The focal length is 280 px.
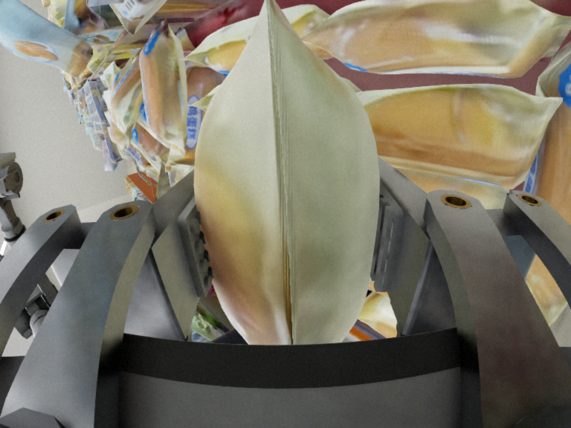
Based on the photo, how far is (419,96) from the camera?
130 millimetres

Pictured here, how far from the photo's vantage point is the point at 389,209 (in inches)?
2.13

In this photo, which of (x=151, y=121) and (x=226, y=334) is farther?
(x=226, y=334)

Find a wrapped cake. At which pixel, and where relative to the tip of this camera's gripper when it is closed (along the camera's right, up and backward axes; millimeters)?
(462,118), offset (83, 32, -6)

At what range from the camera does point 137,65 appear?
1.053ft

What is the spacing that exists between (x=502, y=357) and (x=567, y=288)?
2.2 cm

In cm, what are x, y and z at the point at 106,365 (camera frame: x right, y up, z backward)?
(-1.6, -1.4, -1.9)

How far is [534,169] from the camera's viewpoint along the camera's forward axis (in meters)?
0.112

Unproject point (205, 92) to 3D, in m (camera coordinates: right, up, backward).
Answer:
(-0.085, 0.129, -0.273)

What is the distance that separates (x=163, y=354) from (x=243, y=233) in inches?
1.08

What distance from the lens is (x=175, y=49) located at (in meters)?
0.240

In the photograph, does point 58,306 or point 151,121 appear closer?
point 58,306

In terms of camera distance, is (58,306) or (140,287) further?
(140,287)

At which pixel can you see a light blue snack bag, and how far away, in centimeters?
(57, 52), 20.3 centimeters

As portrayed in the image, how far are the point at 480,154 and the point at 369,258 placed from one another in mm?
98

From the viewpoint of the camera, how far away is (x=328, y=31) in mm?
134

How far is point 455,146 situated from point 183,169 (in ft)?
0.877

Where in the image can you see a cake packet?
(292, 241)

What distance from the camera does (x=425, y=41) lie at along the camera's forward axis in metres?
0.102

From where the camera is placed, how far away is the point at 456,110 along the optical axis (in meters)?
0.114
